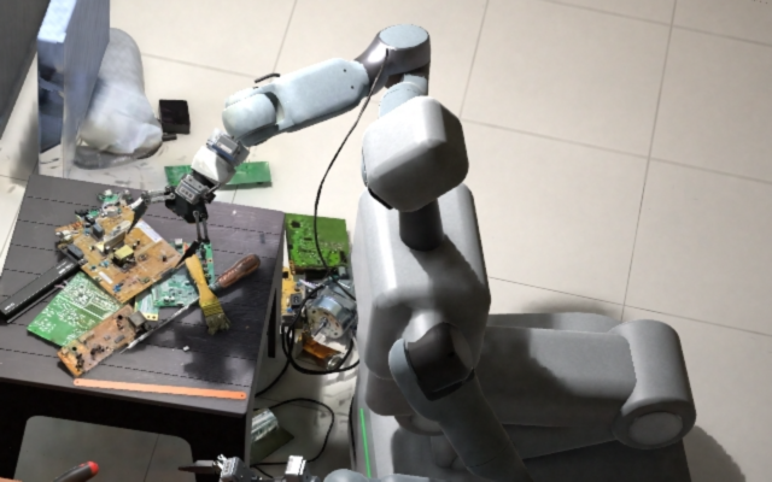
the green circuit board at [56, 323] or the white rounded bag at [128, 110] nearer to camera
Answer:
Looks like the green circuit board.
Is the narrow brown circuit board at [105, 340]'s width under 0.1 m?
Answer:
yes
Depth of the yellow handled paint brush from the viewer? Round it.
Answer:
About 4.6 m.
